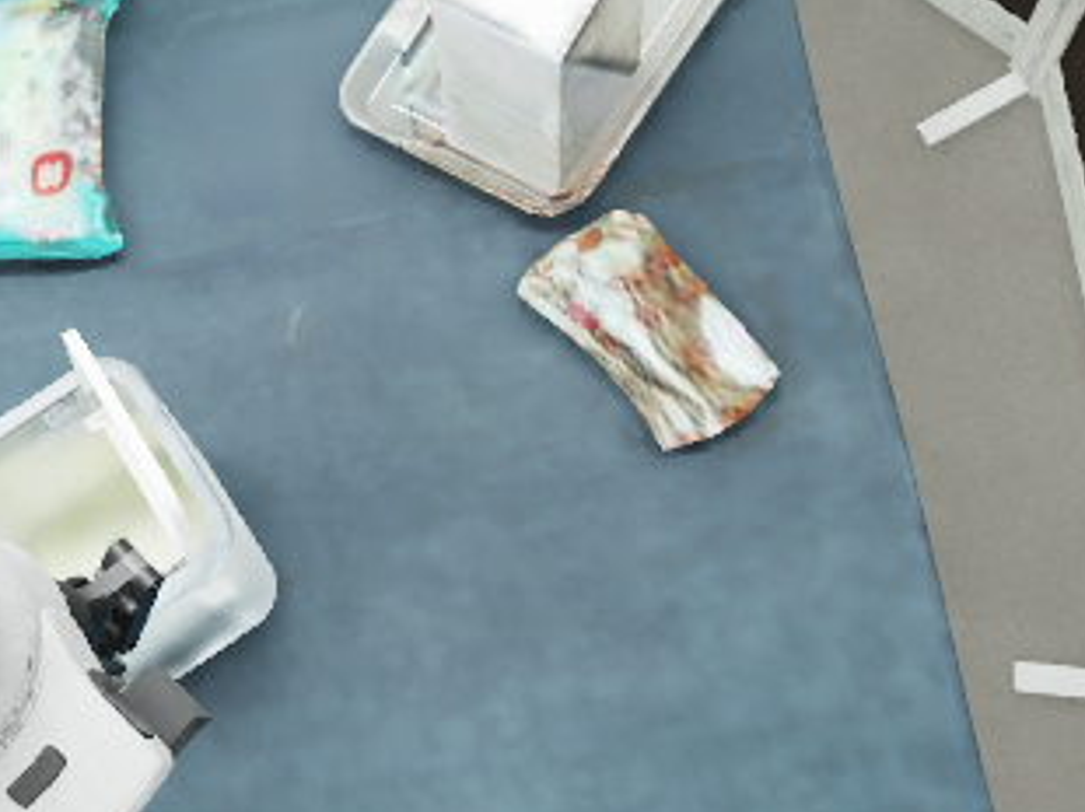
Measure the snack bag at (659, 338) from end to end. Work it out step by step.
Real size ≈ 15.3 cm
Edges: (566, 238), (735, 419)
Size in the image = √((735 - 566)² + (419 - 238)²) = 248 px
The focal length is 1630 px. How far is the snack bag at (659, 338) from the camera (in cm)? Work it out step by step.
Depth = focal length · real size / size in the image = 1630 · 15.3 / 248 = 100.6 cm
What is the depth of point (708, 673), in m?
0.940
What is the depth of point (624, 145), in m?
1.066
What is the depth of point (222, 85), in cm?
112.2
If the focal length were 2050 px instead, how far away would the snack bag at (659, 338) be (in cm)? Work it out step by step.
Depth = focal length · real size / size in the image = 2050 · 15.3 / 248 = 126.5 cm
